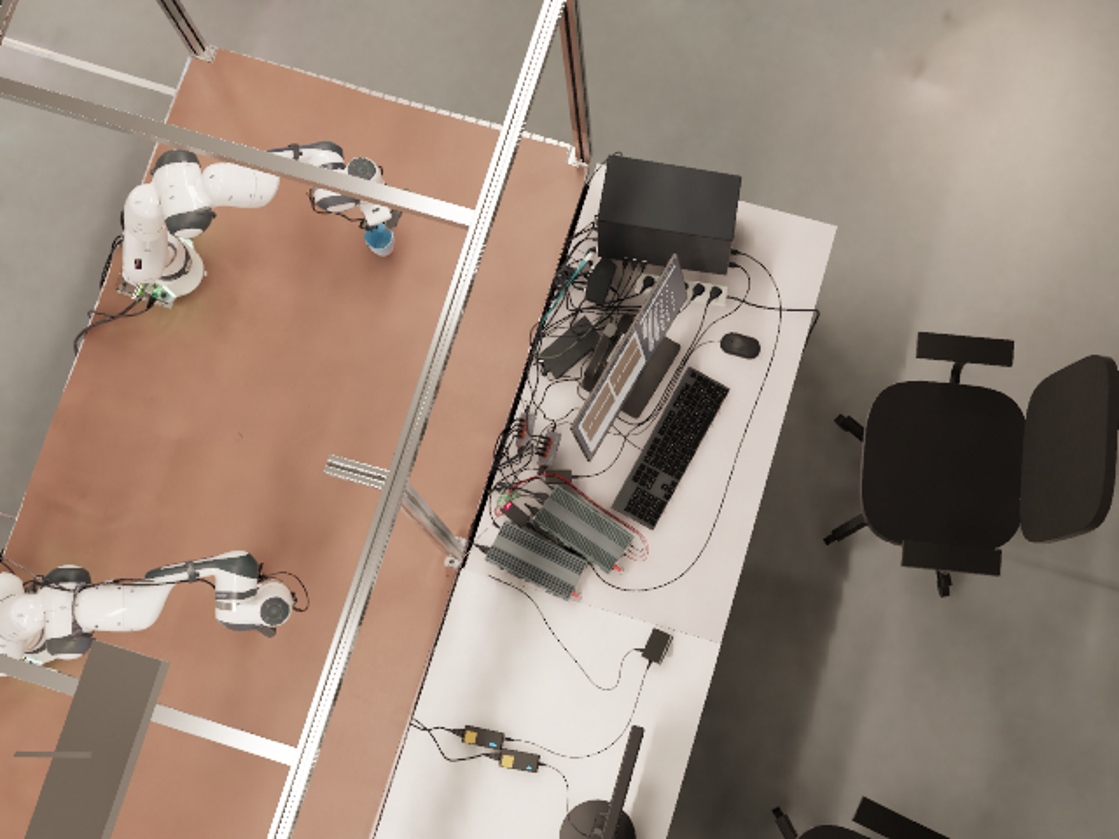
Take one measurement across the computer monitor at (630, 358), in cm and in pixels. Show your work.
Actual size ≈ 53.0 cm
Endpoints: (578, 444), (682, 274)
Size in the image = √((682 − 578)² + (444 − 274)²) = 199 px
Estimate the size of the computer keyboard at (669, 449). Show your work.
Actual size ≈ 44.0 cm
Endpoints: (631, 518), (709, 377)
Size in the image = √((709 − 631)² + (518 − 377)²) = 161 px
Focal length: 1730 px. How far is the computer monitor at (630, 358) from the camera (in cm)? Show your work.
Depth = focal length × actual size ÷ size in the image = 1730 × 53.0 ÷ 199 = 460.8 cm
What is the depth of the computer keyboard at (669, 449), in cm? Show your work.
Depth = focal length × actual size ÷ size in the image = 1730 × 44.0 ÷ 161 = 472.8 cm
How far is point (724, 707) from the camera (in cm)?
527.1
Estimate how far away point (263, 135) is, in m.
4.904
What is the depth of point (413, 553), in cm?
465.3
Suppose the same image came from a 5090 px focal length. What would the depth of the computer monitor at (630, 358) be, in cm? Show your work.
Depth = focal length × actual size ÷ size in the image = 5090 × 53.0 ÷ 199 = 1355.6 cm
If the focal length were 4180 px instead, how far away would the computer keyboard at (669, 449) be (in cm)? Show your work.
Depth = focal length × actual size ÷ size in the image = 4180 × 44.0 ÷ 161 = 1142.4 cm
